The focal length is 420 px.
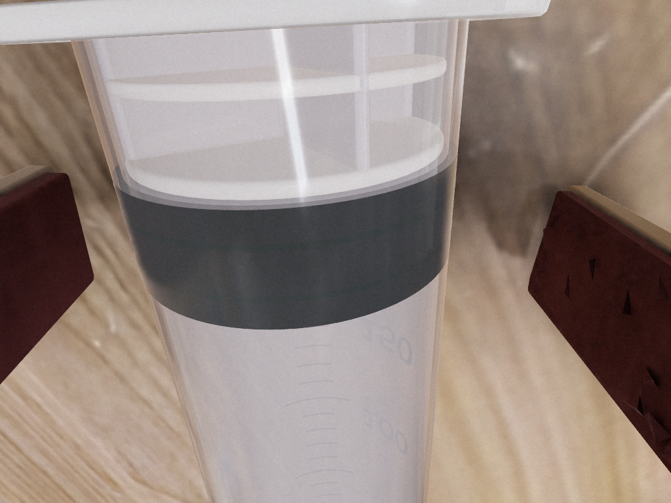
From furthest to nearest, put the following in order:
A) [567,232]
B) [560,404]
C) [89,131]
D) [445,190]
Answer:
[560,404]
[89,131]
[567,232]
[445,190]

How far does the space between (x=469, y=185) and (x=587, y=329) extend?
0.119 ft

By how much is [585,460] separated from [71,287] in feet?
0.451

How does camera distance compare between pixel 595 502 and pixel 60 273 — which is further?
pixel 595 502

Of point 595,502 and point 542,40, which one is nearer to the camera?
point 542,40

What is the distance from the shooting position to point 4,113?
0.093 meters

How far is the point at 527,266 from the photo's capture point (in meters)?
0.096

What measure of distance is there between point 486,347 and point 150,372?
0.311 feet

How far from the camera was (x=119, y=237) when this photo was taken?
0.341 ft

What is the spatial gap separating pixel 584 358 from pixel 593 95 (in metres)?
0.048

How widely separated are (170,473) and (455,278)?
0.392ft

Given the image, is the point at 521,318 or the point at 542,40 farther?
the point at 521,318

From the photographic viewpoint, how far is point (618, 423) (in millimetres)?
114

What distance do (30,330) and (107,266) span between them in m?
0.048

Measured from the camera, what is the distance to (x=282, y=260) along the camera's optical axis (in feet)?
0.143

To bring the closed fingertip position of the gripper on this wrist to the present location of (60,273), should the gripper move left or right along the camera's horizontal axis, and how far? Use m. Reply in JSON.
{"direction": "left", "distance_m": 0.042}

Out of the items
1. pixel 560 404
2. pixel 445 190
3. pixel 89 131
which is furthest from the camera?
pixel 560 404

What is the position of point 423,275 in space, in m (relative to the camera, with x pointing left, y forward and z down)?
(-0.011, 0.053, 0.003)

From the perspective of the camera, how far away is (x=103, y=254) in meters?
0.107

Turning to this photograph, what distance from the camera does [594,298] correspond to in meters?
0.064

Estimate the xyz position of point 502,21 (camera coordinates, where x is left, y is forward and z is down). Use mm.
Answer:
(-29, 75, -41)

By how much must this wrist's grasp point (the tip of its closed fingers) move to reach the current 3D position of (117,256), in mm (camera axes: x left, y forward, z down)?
(51, 28, 4)

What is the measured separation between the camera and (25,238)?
61 millimetres

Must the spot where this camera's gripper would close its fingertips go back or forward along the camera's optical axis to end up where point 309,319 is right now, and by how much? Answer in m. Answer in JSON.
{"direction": "back", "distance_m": 0.031}

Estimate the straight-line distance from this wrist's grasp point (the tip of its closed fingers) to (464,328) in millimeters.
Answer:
50

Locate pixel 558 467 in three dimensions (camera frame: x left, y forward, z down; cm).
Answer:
(-6.5, 12.4, 6.3)

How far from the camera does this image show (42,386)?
13.2 centimetres
